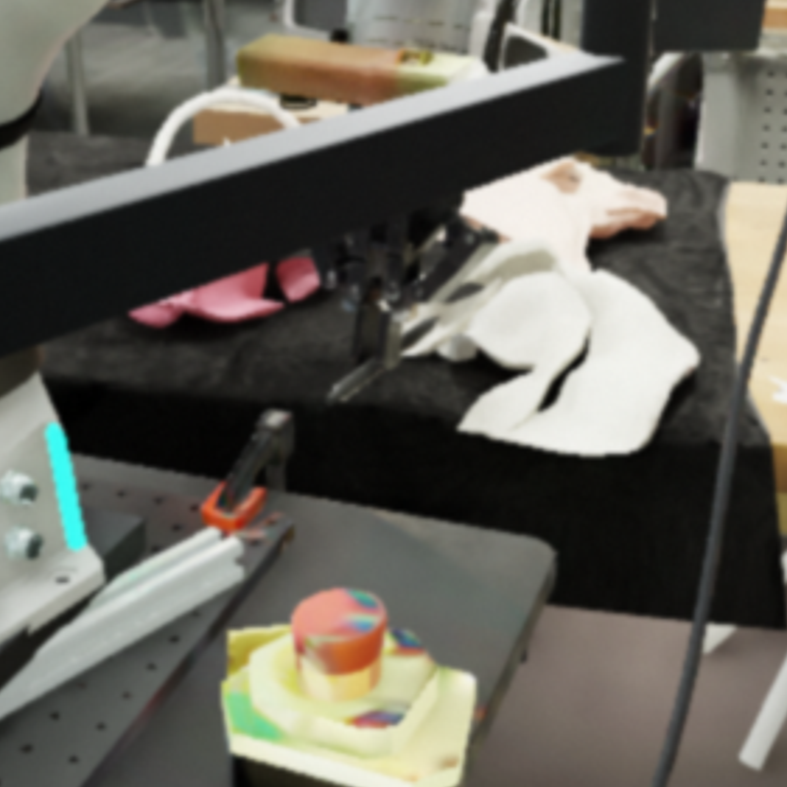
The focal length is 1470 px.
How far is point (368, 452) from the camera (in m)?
1.014
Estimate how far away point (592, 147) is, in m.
0.472
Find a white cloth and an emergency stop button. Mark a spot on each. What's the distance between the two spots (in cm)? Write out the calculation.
White cloth: pixel (634, 331), depth ≈ 104.1 cm
Emergency stop button: pixel (317, 693), depth ≈ 62.6 cm
Difference across the image ≈ 23.8 cm
Depth difference = 104.1 - 62.6 = 41.5 cm
Distance = sqrt(difference across the image^2 + depth difference^2) = sqrt(23.8^2 + 41.5^2) = 47.8 cm
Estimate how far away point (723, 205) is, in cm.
142.0
